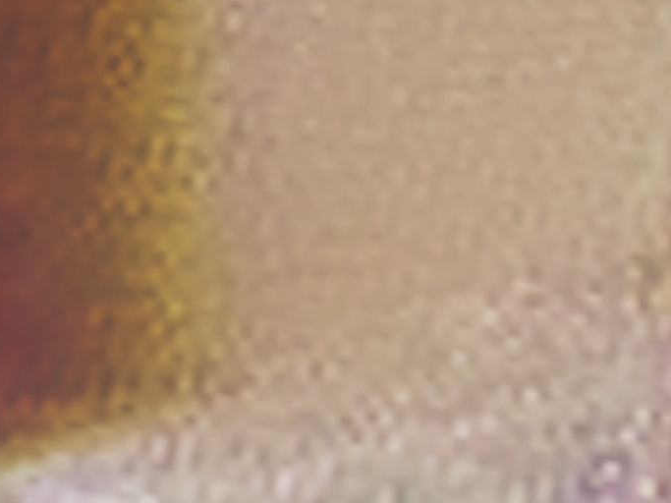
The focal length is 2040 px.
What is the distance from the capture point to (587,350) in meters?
0.244

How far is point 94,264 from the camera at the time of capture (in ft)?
0.802

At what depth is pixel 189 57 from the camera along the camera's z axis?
0.256 m

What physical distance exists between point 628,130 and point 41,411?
0.081 m

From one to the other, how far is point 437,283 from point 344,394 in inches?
0.72

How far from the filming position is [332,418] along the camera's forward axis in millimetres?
239

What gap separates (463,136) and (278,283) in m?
0.030

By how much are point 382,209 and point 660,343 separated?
3.7cm

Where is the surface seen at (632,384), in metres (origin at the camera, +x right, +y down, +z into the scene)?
(0.035, 0.016, 0.243)

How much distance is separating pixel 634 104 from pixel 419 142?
28 mm

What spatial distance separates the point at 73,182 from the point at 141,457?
0.036m

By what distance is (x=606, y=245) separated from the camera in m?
0.250

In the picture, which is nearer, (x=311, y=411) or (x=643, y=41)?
(x=311, y=411)

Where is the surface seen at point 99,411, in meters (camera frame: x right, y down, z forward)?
(-0.027, 0.019, 0.237)

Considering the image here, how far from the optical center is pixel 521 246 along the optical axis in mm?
249

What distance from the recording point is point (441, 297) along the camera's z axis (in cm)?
24.6

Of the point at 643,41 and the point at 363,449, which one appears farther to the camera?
the point at 643,41

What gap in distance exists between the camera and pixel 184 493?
234 mm

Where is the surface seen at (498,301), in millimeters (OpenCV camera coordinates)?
(20, 6, 246)

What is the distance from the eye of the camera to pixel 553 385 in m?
0.242
